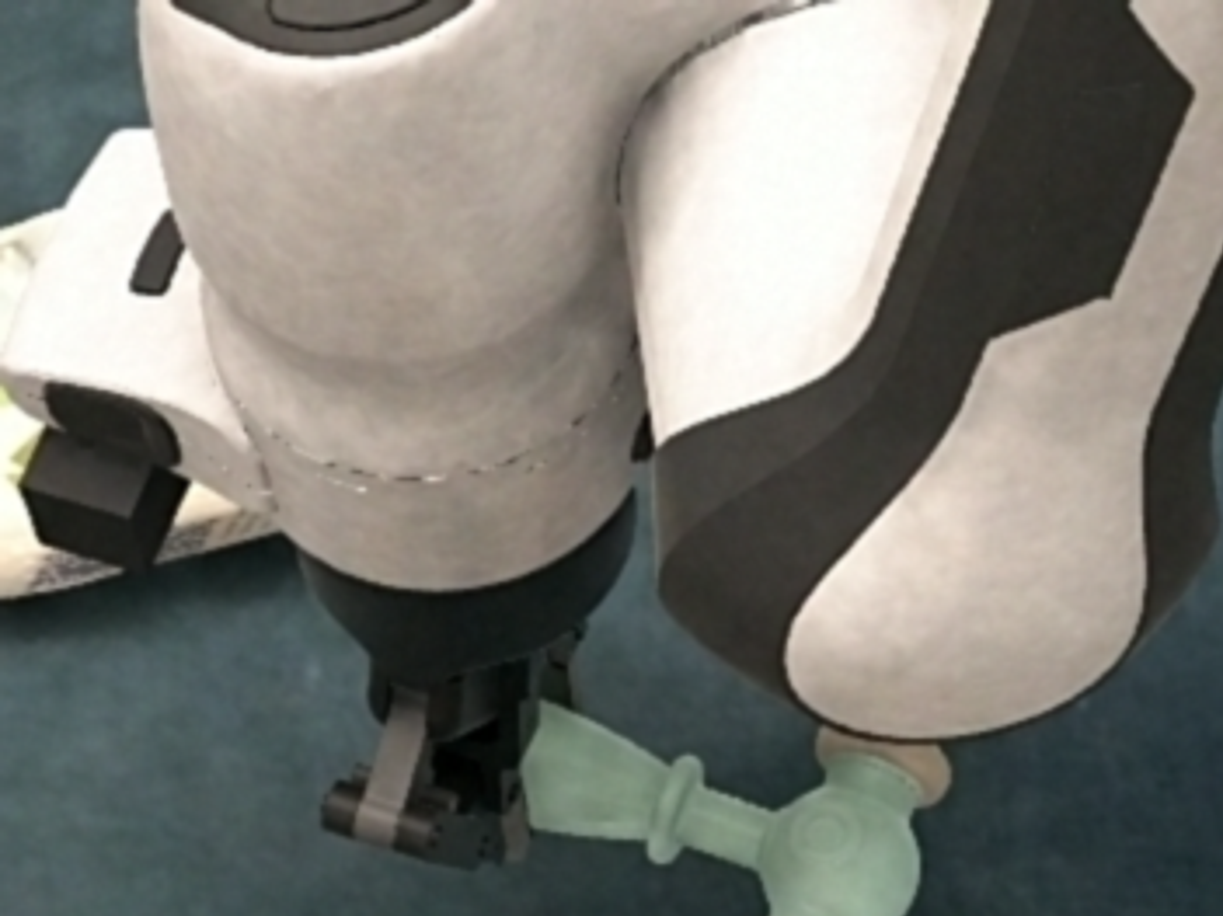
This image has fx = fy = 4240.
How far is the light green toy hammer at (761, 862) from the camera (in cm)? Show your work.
Physical span ≈ 9.5 cm
Opposite edges: (530, 819), (916, 891)
Span in pixels = √((916 − 530)² + (891 − 819)²) = 393 px
Distance from the camera = focal length × physical span / span in pixels = 4240 × 9.5 / 393 = 102.5 cm
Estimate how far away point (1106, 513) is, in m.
0.72
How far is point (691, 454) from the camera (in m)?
0.73
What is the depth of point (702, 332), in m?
0.74
